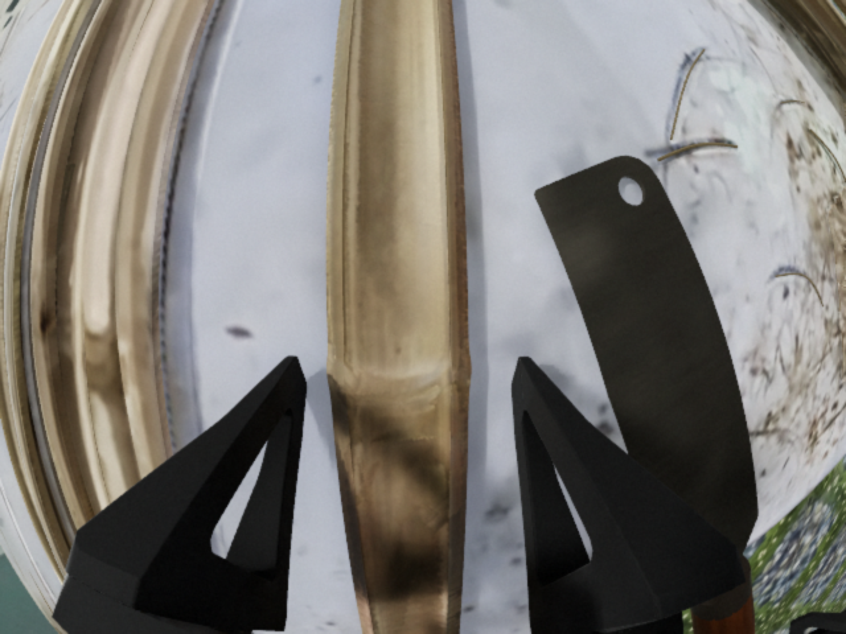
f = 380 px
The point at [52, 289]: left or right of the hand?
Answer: left
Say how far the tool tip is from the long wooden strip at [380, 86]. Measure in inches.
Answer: 3.5
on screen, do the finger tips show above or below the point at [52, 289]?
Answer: below
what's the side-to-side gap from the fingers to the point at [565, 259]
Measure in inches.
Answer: right by 1.8
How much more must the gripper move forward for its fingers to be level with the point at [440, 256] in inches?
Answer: 0.7
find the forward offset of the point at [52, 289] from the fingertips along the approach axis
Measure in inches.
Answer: 0.5
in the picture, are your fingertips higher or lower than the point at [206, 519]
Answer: higher
